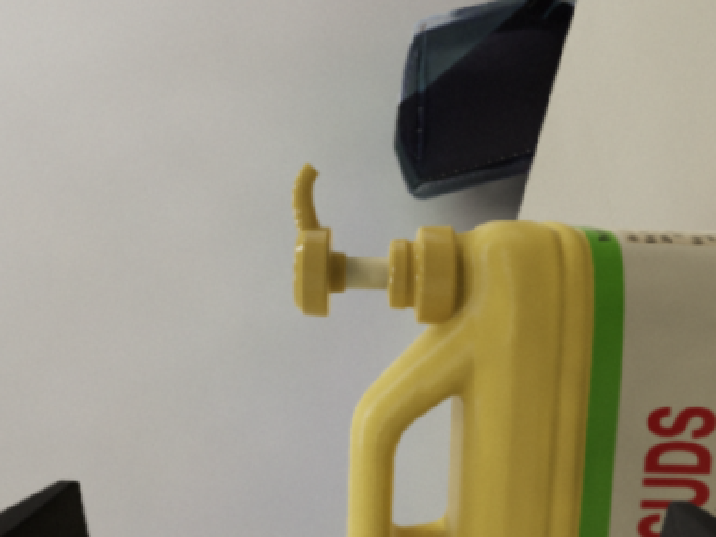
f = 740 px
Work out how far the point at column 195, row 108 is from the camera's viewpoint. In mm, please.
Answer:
Depth: 1312 millimeters.
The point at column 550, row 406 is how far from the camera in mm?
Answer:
The camera is 236 millimeters from the point at column 550, row 406.
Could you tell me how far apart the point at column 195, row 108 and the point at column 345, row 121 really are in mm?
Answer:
About 264 millimeters, straight-line.
